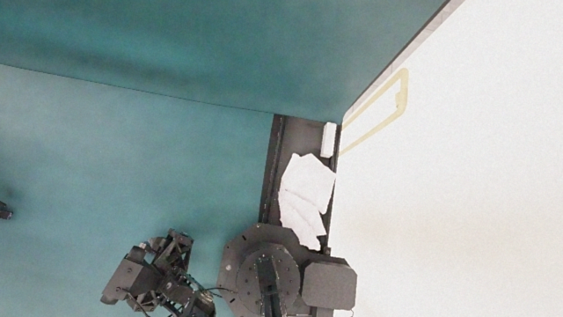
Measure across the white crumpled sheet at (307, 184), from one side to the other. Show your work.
Actual size ≈ 10.0 cm
Edge pixels: (299, 197), (321, 163)
Apparent size = √((321 - 299)² + (197 - 163)²) = 40 px
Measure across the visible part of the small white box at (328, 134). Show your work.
Actual size ≈ 9.0 cm
Edge pixels: (326, 156), (330, 123)
Apparent size = √((330 - 326)² + (156 - 123)²) = 33 px
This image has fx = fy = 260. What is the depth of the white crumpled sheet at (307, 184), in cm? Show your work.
Depth = focal length · actual size / apparent size = 260 · 10.0 / 40 = 65.0 cm
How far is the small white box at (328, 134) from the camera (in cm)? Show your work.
Depth = focal length · actual size / apparent size = 260 · 9.0 / 33 = 70.9 cm
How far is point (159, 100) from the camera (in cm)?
66.3
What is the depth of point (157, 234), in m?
0.596
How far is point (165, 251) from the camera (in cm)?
48.7
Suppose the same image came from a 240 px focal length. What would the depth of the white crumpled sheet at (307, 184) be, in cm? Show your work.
Depth = focal length · actual size / apparent size = 240 · 10.0 / 40 = 60.0 cm
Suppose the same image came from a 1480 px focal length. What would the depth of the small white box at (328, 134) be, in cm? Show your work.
Depth = focal length · actual size / apparent size = 1480 · 9.0 / 33 = 403.6 cm
